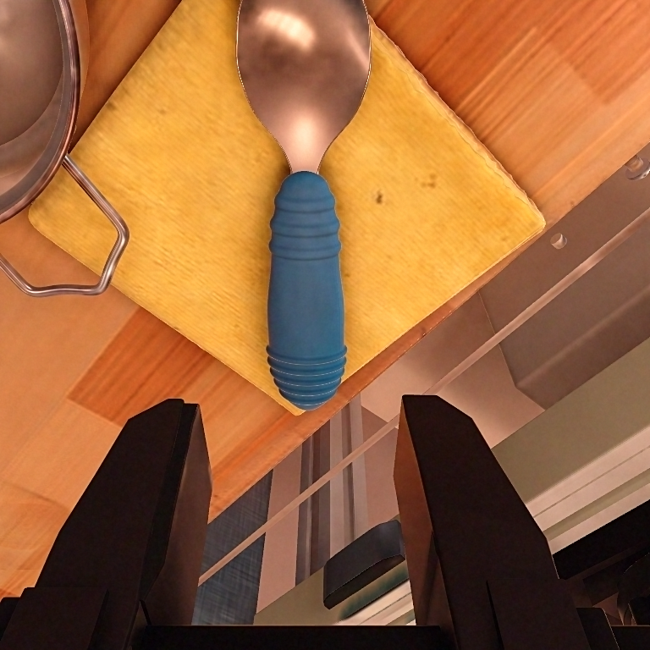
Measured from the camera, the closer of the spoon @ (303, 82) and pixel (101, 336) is the spoon @ (303, 82).
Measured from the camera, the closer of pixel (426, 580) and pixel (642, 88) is pixel (426, 580).
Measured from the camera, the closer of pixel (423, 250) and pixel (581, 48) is pixel (581, 48).
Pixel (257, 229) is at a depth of 16.7 centimetres.
